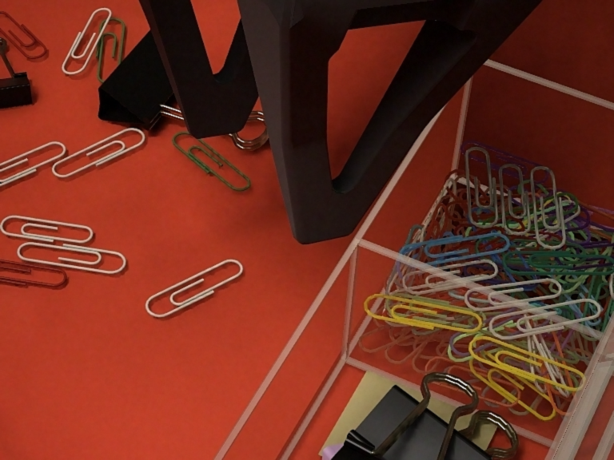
dist the black binder clip at (351,452) to the white paperclip at (530,281) (cm) = 8
straight-line distance the spot at pixel (281,62) to the white paper clip at (73,46) (cm) = 22
distance from camera to the white paperclip at (530,281) (cm) = 43
depth at the white paper clip at (73,46) (cm) = 52
camera-to-black binder clip at (351,452) distance (cm) = 38
camera depth of the spot at pixel (281,62) (cm) = 31
